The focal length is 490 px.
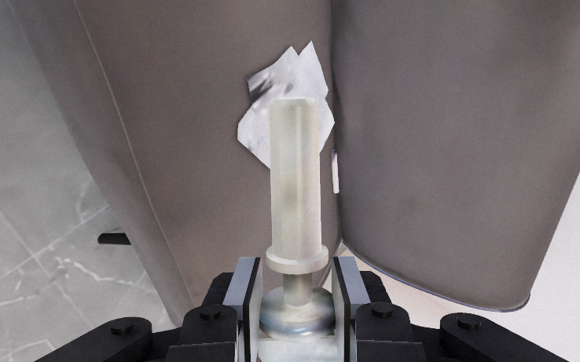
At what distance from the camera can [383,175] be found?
3.943 feet

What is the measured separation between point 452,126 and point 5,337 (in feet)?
3.69

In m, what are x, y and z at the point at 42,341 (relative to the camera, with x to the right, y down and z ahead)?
(-0.624, 0.403, 1.248)

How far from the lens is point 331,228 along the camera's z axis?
4.635 feet

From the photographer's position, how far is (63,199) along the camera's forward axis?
3.638ft

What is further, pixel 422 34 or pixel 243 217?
pixel 243 217

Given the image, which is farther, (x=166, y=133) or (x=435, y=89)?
(x=435, y=89)

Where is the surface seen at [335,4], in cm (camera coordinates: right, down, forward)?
(9.6, -37.7, 103.2)

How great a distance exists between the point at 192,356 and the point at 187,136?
774 mm

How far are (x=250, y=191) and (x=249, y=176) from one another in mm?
41

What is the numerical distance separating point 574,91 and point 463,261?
543 mm

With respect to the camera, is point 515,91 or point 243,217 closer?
point 515,91

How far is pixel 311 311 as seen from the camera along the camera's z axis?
0.14 m

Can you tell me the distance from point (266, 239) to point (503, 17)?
2.266ft

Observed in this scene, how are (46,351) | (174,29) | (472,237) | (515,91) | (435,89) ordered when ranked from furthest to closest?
1. (46,351)
2. (472,237)
3. (435,89)
4. (515,91)
5. (174,29)

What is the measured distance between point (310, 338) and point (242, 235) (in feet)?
3.13

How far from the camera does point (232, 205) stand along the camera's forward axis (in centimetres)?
101.2

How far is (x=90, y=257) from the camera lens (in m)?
1.24

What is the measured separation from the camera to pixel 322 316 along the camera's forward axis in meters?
0.14

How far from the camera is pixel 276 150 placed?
134 mm

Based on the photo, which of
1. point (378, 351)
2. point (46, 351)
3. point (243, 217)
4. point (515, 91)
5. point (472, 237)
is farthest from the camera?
point (46, 351)

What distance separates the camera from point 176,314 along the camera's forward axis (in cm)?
122.9

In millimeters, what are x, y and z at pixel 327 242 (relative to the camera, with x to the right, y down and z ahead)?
(108, 177, 1406)
